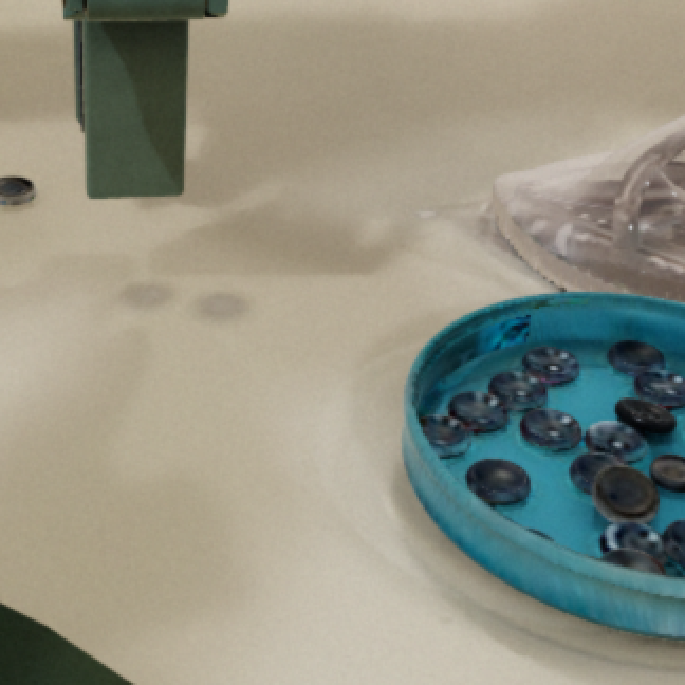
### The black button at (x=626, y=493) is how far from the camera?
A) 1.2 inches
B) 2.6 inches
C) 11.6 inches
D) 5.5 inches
C) 11.6 inches

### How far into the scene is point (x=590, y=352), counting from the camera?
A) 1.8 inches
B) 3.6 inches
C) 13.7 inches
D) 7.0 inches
C) 13.7 inches

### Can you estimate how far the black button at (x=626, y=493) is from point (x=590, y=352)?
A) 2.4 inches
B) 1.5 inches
A) 2.4 inches

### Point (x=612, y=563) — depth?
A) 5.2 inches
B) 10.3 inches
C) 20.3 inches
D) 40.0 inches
B) 10.3 inches

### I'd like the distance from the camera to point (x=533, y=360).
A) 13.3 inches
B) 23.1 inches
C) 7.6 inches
A) 13.3 inches

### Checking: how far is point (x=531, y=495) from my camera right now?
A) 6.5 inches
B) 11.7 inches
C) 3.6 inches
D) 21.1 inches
B) 11.7 inches

